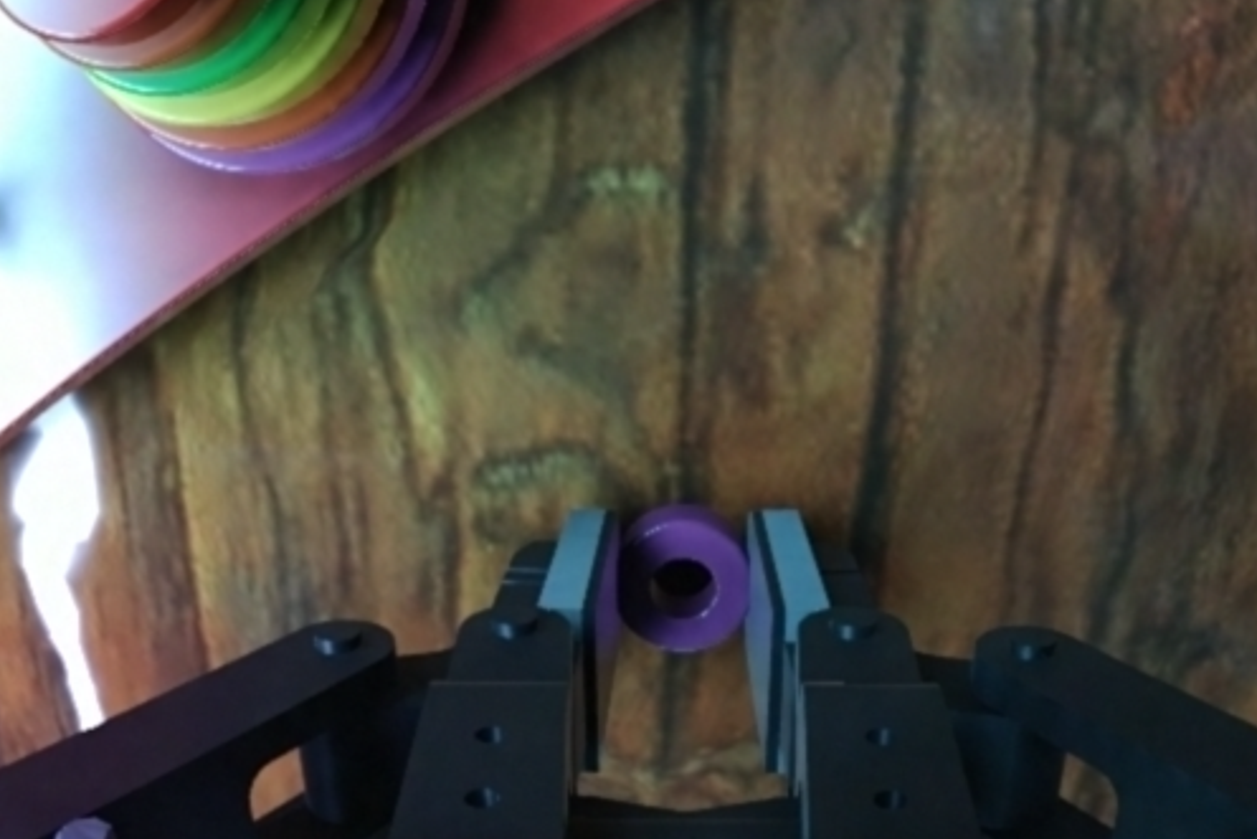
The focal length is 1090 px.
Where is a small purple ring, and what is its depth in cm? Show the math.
Position in the image: (634, 576)
Endpoints: (682, 504), (682, 650)
Apparent size = 650 - 504 = 146 px
Real size ≈ 2.1 cm
Depth = focal length · real size / apparent size = 1090 · 2.1 / 146 = 15.7 cm
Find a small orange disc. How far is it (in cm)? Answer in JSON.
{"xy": [239, 8], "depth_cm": 9.2}
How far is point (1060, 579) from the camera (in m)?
0.16
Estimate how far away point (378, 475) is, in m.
0.16
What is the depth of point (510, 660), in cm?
10.5
